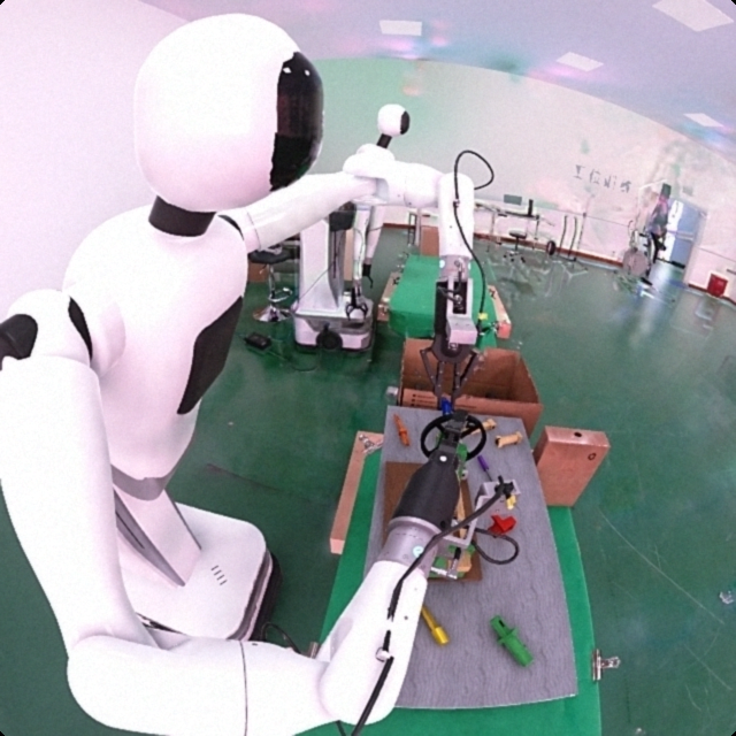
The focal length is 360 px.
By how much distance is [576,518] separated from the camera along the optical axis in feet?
4.979

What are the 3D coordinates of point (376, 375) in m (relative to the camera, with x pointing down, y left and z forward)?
(0.053, -0.062, 2.549)

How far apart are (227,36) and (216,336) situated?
1.167 ft

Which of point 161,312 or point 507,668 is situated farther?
point 507,668

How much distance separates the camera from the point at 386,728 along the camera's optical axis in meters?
0.403

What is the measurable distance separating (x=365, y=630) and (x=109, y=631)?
0.213m

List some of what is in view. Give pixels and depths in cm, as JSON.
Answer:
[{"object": "small brown cardboard box", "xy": [558, 461], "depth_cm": 75.8}]

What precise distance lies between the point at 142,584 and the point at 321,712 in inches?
44.24

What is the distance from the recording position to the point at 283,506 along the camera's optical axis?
62.09 inches

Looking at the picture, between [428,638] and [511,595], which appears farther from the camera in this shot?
[511,595]

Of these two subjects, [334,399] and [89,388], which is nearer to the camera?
[89,388]

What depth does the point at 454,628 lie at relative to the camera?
45.2 cm

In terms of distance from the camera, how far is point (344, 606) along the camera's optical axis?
625 mm

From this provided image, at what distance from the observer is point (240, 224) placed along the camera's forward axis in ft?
1.848

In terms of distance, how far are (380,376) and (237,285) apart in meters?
2.096

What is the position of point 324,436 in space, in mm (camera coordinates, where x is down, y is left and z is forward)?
(391, 247, 2003)

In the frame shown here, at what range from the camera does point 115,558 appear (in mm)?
207

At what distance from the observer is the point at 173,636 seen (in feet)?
0.719
